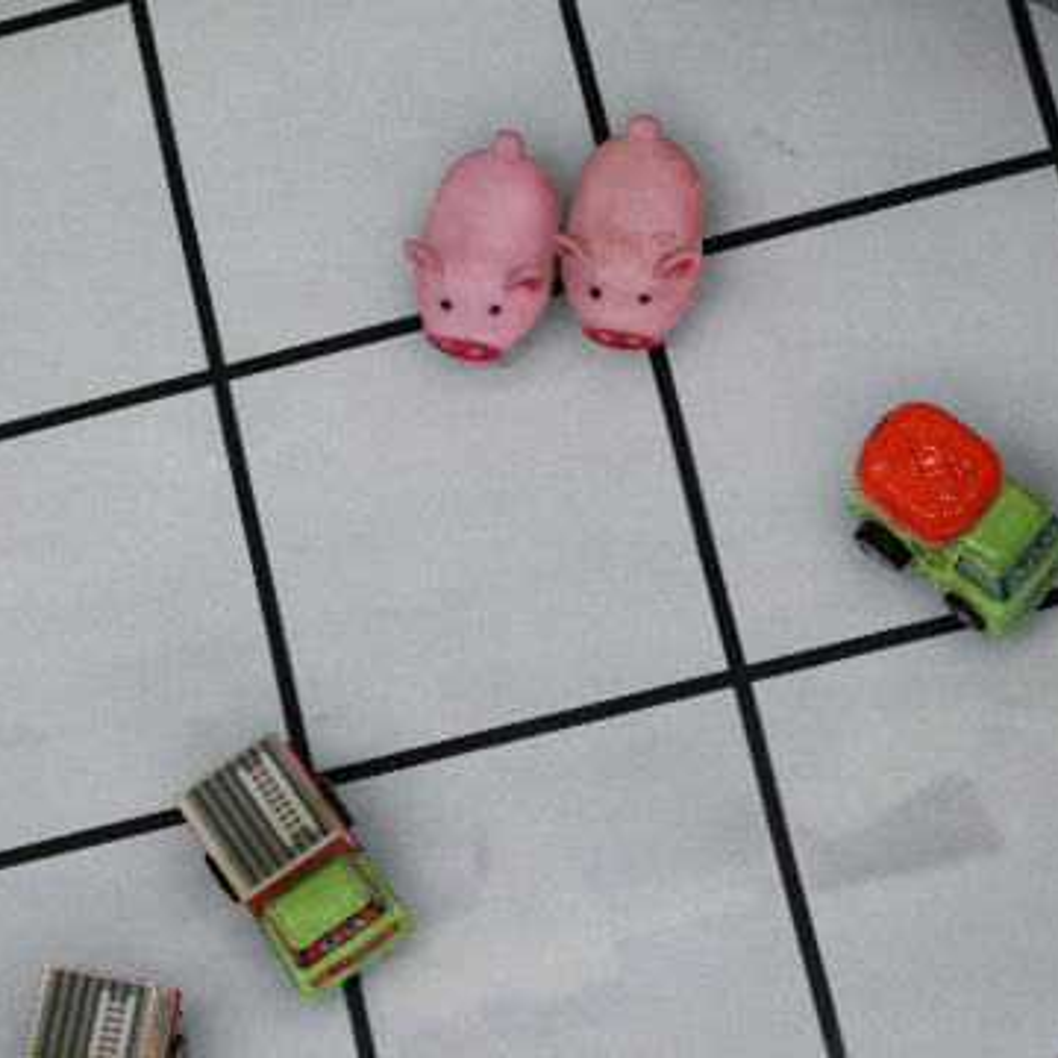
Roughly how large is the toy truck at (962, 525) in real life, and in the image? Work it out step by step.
True size: about 5.4 cm
Opposite edges: (861, 445), (1046, 593)
Apparent size = sqrt((1046 - 861)^2 + (593 - 445)^2) = 237 px
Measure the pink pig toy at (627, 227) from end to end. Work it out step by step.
True size: about 5.2 cm
Opposite edges: (623, 349), (632, 118)
Apparent size = sqrt((632 - 623)^2 + (349 - 118)^2) = 231 px
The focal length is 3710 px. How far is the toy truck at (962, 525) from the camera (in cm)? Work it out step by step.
Distance = focal length * true size / apparent size = 3710 * 5.4 / 237 = 84.5 cm
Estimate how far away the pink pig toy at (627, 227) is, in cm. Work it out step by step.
Distance = focal length * true size / apparent size = 3710 * 5.2 / 231 = 83.5 cm
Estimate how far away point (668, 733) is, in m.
0.824
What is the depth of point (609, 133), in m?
0.863
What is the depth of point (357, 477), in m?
0.852
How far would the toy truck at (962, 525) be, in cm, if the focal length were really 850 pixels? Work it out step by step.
Distance = focal length * true size / apparent size = 850 * 5.4 / 237 = 19.4 cm
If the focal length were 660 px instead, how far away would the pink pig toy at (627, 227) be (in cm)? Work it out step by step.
Distance = focal length * true size / apparent size = 660 * 5.2 / 231 = 14.9 cm
